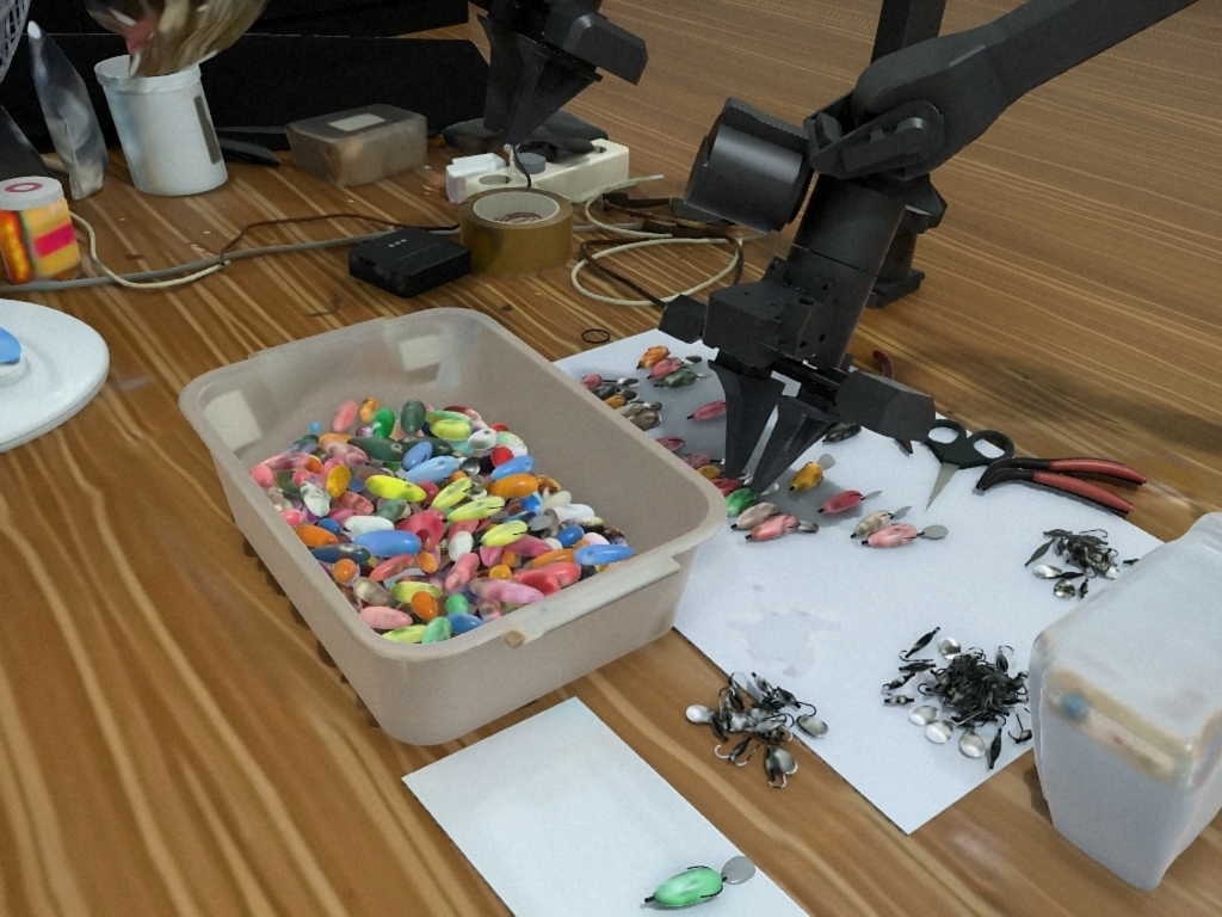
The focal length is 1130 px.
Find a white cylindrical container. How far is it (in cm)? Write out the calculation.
Location: (150, 135)
Edges: (118, 135), (209, 111)
Size in pixels = sqrt((209 - 118)^2 + (135 - 111)^2) = 94 px
True size: about 9.5 cm
Distance from the camera = focal length * true size / size in pixels = 1130 * 9.5 / 94 = 114.2 cm
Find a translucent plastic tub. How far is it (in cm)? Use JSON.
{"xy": [423, 681], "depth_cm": 52.9}
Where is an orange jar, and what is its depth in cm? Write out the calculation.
Location: (23, 238)
Edges: (31, 209), (46, 282)
Size in pixels = sqrt((46 - 31)^2 + (282 - 209)^2) = 75 px
True size: about 6.6 cm
Distance from the camera = focal length * true size / size in pixels = 1130 * 6.6 / 75 = 99.4 cm
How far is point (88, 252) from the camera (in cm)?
106.6
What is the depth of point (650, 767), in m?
0.569
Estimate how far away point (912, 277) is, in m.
1.029
